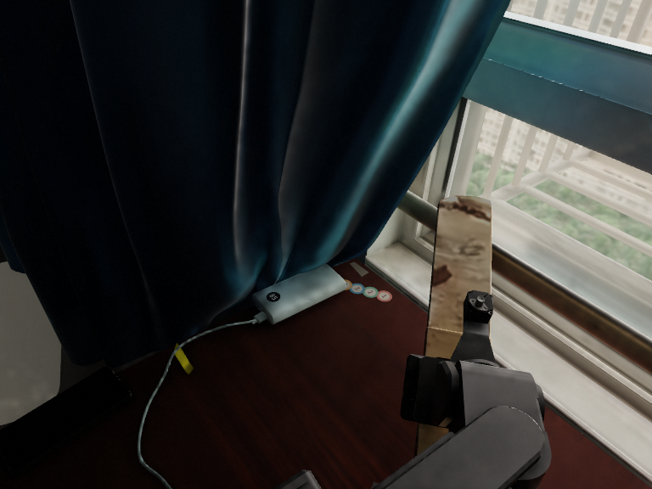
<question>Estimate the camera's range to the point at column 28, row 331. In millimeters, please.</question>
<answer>868 millimetres</answer>
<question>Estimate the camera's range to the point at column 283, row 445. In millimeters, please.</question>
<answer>612 millimetres</answer>
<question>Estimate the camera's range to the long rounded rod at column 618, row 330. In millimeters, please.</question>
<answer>575 millimetres</answer>
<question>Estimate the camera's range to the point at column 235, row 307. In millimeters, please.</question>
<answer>1693 millimetres</answer>
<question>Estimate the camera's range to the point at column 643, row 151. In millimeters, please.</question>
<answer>543 millimetres</answer>
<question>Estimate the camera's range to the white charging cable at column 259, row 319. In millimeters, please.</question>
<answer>763 millimetres</answer>
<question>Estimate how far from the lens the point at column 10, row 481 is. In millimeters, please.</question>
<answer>566 millimetres</answer>
